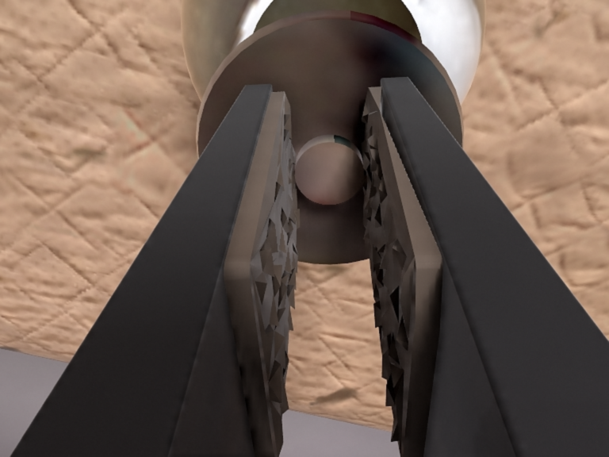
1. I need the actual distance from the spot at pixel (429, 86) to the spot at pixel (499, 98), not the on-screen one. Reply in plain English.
The spot at pixel (429, 86) and the spot at pixel (499, 98) are 133 millimeters apart.
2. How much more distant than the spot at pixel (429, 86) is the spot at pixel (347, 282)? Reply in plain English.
Behind the spot at pixel (429, 86), at a greater camera distance, sits the spot at pixel (347, 282), by 169 millimeters.
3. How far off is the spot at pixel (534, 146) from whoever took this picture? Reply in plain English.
The distance between the lens and the spot at pixel (534, 146) is 202 millimeters.
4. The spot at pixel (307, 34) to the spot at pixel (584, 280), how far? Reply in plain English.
The Euclidean distance from the spot at pixel (307, 34) to the spot at pixel (584, 280) measures 220 millimeters.
